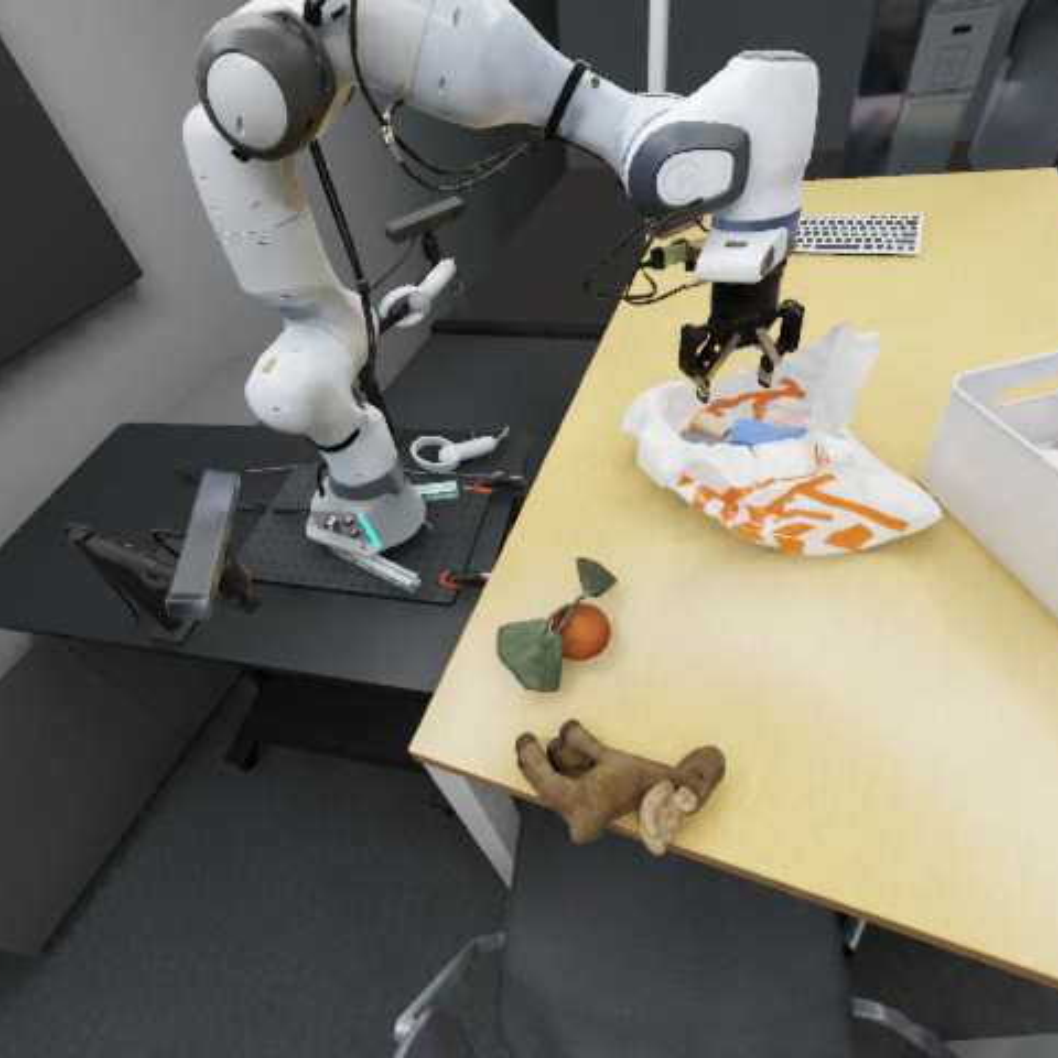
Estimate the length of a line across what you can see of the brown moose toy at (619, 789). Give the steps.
Physical span ~ 19.5 cm
Opposite edges: (520, 770), (702, 805)
Span in the image = sqrt((702 - 520)**2 + (805 - 770)**2) = 185 px
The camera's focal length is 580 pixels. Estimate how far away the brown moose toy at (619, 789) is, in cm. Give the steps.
Depth = focal length * physical span / span in the image = 580 * 19.5 / 185 = 61.1 cm
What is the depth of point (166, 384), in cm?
202.8
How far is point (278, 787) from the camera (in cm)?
175.9
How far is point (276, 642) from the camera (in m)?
0.982
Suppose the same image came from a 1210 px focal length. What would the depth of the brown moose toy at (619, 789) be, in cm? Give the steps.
Depth = focal length * physical span / span in the image = 1210 * 19.5 / 185 = 127.5 cm
